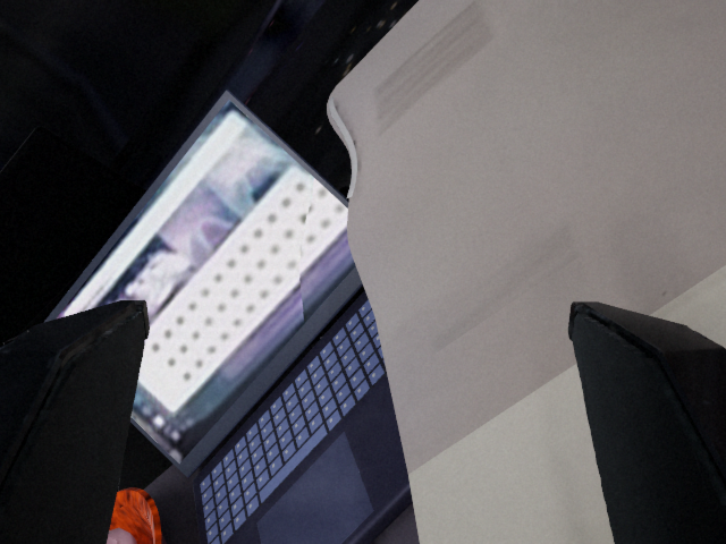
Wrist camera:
Say the depth of the surface at x=374, y=421.
[1] 13 inches
[2] 101 inches
[3] 51 inches
[4] 26 inches
-> [4]
Let me know whether the surface at x=170, y=377 is farther from the camera than 20 inches.
[1] No
[2] Yes
-> [2]
How do the surface at x=214, y=540 and the surface at x=607, y=459 compare, which is closer to the camera?
[1] the surface at x=214, y=540
[2] the surface at x=607, y=459
-> [2]
How far does the camera sit from the surface at x=487, y=394?
[1] 9 inches
[2] 15 inches
-> [2]
What's the spatial distance between the surface at x=170, y=377 and the surface at x=18, y=511?
[1] 16 inches
[2] 31 inches
-> [2]
